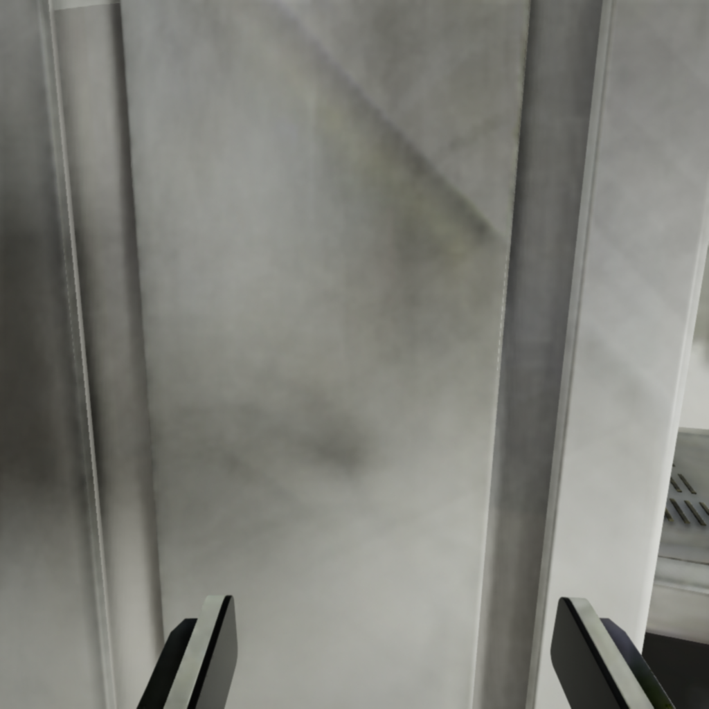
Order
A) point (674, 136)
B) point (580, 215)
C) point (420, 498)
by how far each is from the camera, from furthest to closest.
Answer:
point (420, 498)
point (580, 215)
point (674, 136)

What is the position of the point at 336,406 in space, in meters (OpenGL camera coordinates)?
(-0.007, -0.022, -0.212)

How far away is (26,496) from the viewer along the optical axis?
0.274 meters

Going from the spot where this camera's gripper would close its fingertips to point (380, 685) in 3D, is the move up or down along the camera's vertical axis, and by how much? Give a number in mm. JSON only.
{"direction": "down", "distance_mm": 85}

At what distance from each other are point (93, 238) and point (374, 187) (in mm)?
150

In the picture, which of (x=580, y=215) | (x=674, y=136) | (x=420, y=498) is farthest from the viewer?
(x=420, y=498)

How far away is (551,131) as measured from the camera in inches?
7.44

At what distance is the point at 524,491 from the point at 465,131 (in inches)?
5.80

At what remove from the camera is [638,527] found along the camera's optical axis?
0.187 metres

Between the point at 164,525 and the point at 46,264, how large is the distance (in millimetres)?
137

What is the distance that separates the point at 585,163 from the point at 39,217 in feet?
0.777

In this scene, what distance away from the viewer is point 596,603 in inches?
7.73

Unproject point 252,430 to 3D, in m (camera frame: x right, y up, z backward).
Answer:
(-0.045, -0.034, -0.225)

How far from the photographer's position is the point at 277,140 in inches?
7.73

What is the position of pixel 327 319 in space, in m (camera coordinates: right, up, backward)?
(-0.011, 0.014, -0.205)

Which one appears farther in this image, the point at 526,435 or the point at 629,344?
the point at 526,435

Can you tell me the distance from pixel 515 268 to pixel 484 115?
0.192 feet

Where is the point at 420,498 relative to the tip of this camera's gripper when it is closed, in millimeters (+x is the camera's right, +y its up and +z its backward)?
(17, 8, -63)

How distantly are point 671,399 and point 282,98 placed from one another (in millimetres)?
178

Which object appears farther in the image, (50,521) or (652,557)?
(50,521)

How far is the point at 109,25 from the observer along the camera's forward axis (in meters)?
0.228

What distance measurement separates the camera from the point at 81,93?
238 mm

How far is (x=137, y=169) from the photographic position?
214 millimetres

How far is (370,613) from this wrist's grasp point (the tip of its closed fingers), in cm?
9.4

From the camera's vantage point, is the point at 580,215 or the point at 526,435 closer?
the point at 580,215

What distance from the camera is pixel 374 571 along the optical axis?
0.223 metres

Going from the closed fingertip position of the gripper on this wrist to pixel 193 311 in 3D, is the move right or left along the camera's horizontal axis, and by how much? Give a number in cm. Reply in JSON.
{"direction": "left", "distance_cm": 8.0}
